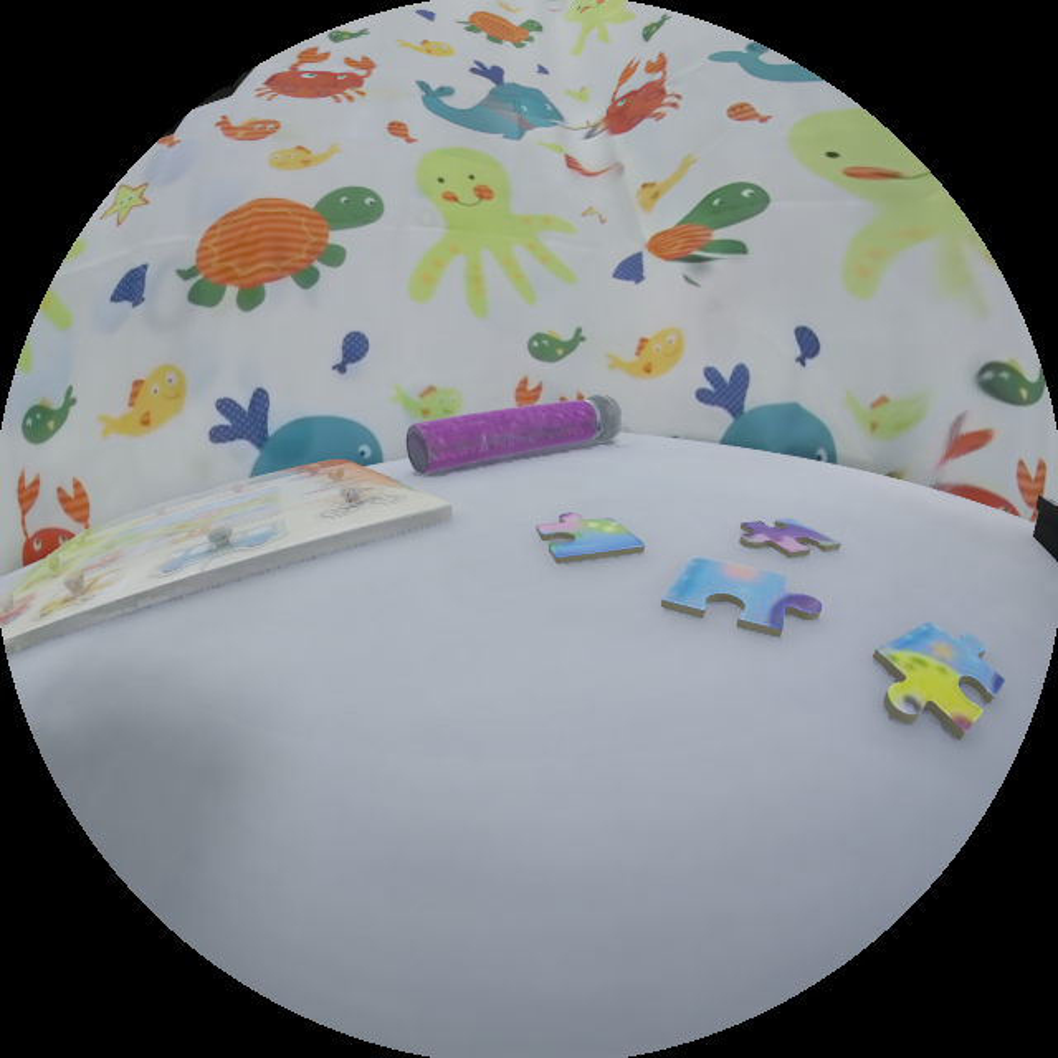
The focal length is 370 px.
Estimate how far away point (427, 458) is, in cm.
24.4
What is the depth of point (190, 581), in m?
0.091
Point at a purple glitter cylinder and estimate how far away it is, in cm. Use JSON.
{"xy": [435, 455], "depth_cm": 24.6}
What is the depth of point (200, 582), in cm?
9.3
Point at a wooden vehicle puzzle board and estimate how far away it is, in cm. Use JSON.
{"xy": [119, 551], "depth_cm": 8.9}
